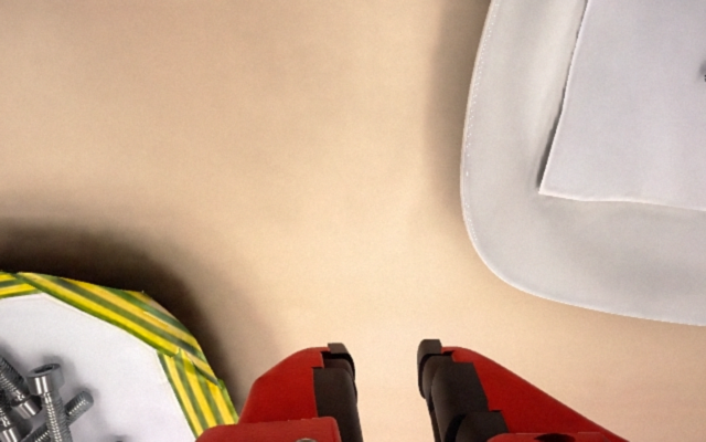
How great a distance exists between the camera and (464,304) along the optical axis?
0.729 ft

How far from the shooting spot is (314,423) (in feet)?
0.28

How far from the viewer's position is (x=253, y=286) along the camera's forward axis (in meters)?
0.21

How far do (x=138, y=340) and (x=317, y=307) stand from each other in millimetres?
57

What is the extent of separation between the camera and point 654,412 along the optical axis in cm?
24.9

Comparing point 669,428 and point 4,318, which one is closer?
point 4,318

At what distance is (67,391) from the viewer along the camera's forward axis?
21.6 centimetres

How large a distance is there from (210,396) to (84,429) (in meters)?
0.06

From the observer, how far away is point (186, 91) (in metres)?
0.18

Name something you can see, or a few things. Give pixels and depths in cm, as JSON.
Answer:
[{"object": "long grey bolt", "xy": [83, 401], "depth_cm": 21.0}, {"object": "short grey bolt", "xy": [53, 376], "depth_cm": 20.1}]

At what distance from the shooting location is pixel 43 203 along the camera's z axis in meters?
0.20

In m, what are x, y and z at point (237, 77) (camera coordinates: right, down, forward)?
(-0.031, -0.039, 0.185)

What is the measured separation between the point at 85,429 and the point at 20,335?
4.2cm

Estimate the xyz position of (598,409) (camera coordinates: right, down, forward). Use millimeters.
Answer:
(89, 68, 246)

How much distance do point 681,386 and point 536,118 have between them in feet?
0.43

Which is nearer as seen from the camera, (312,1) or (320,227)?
(312,1)

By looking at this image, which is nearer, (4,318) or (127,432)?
(4,318)

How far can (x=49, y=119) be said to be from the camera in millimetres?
186
